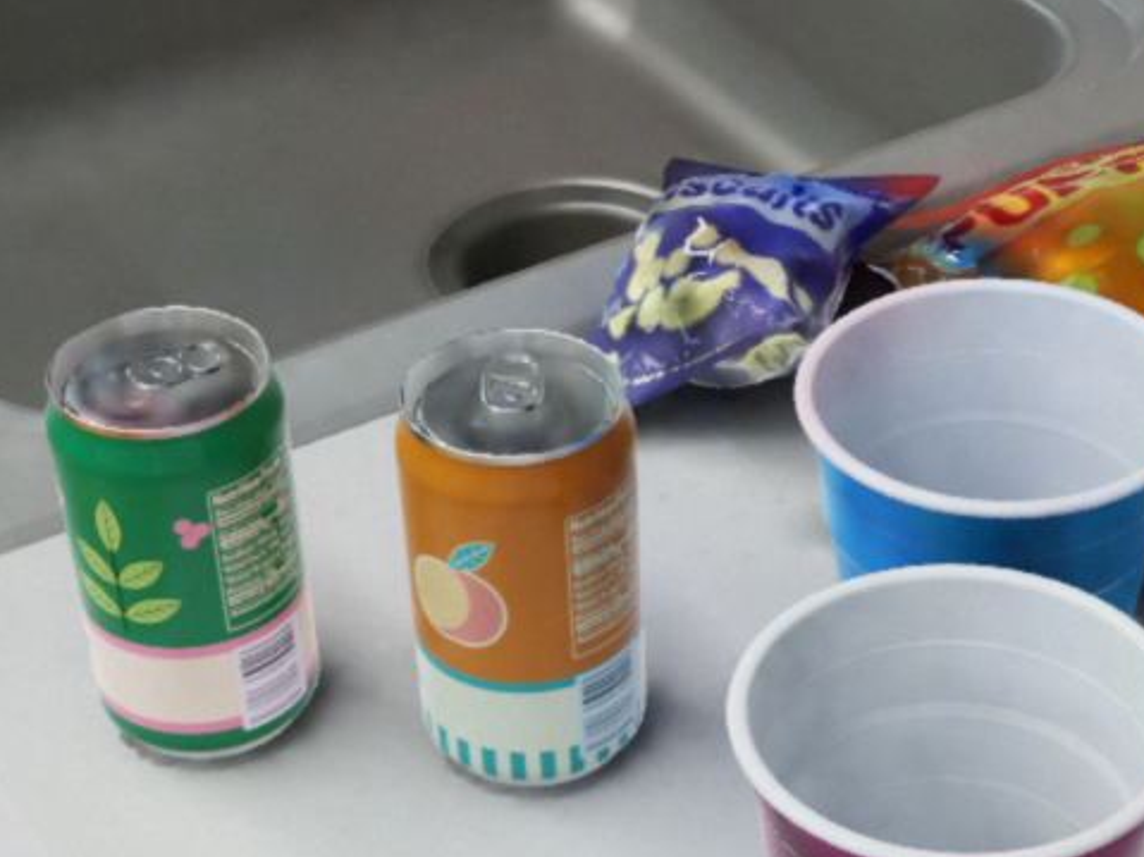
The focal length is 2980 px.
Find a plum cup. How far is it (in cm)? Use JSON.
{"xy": [1044, 769], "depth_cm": 64.1}
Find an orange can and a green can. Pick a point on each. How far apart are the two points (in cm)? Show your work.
Orange can: pixel (543, 488), depth ~ 68.8 cm
Green can: pixel (180, 636), depth ~ 73.1 cm
Offset in the image plane ~ 9.7 cm
Depth offset = 73.1 - 68.8 = 4.3 cm
Distance = sqrt(offset in the image plane**2 + depth offset**2) = sqrt(9.7**2 + 4.3**2) = 10.6 cm
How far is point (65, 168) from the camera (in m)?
1.22
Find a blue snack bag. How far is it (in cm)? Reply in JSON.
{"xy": [753, 256], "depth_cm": 85.5}
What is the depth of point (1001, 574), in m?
0.62
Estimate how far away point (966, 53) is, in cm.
111.5
